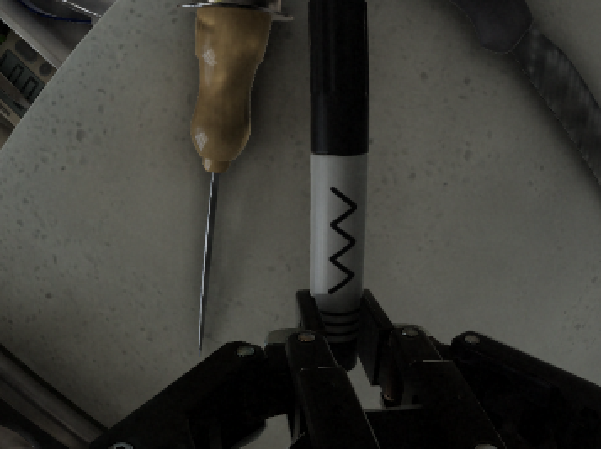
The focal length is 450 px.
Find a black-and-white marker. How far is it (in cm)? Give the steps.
Position in the image: (329, 222)
Edges: (309, 261), (364, 262)
Apparent size = sqrt((364 - 309)**2 + (262 - 261)**2) = 55 px
Actual size ~ 1.9 cm
Distance from the camera = focal length * actual size / apparent size = 450 * 1.9 / 55 = 15.5 cm
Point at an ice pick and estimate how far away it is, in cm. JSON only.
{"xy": [239, 36], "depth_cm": 15.0}
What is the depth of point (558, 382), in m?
0.097
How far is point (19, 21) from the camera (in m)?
0.265
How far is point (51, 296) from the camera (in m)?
0.225
